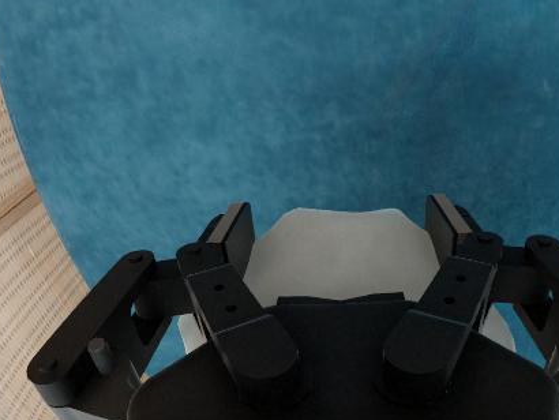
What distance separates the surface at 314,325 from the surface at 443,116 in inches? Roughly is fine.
Estimated: 12 inches.
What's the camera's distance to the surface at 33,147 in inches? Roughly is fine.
16 inches.
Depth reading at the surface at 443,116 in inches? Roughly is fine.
It's 12 inches away.
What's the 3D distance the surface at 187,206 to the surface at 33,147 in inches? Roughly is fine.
Just about 9 inches.
